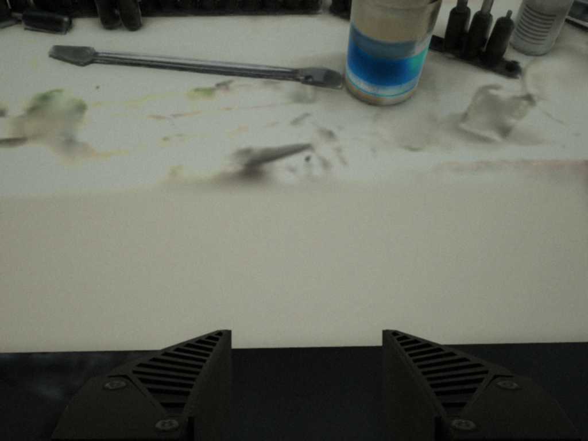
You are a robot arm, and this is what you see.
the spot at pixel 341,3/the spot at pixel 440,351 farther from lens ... spot at pixel 341,3
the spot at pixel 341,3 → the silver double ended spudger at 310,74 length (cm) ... 6.5
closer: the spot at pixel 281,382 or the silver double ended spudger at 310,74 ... spot at pixel 281,382
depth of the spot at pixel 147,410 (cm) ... 11.3
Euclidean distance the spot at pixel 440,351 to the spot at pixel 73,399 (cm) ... 9.8
